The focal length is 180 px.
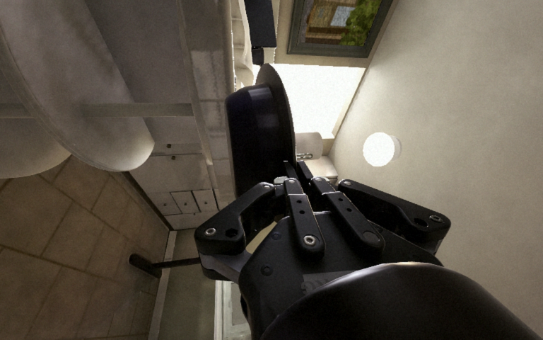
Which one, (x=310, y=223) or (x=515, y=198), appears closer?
(x=310, y=223)

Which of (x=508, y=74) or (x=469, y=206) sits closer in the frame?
(x=508, y=74)

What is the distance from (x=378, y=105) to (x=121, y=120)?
6.046 feet

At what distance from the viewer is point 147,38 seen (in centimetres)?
48.8

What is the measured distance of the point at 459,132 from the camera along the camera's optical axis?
3.498 ft

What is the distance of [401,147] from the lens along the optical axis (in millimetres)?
1443

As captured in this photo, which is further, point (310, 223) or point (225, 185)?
point (225, 185)

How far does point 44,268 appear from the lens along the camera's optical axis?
0.879 meters

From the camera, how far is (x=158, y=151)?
136.3 cm

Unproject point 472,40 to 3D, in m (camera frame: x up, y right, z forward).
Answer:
(0.694, 1.076, 0.986)

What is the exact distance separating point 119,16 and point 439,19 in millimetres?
1658

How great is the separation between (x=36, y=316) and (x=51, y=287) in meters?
0.113

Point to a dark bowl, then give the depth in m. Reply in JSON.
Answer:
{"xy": [249, 117], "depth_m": 0.174}

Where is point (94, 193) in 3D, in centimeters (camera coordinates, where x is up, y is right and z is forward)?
(-15.5, -115.8, 120.5)

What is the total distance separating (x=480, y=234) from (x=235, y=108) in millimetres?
1488

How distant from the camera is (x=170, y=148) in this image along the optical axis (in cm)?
136.0

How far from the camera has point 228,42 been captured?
269 millimetres

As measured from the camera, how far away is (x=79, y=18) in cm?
40.2
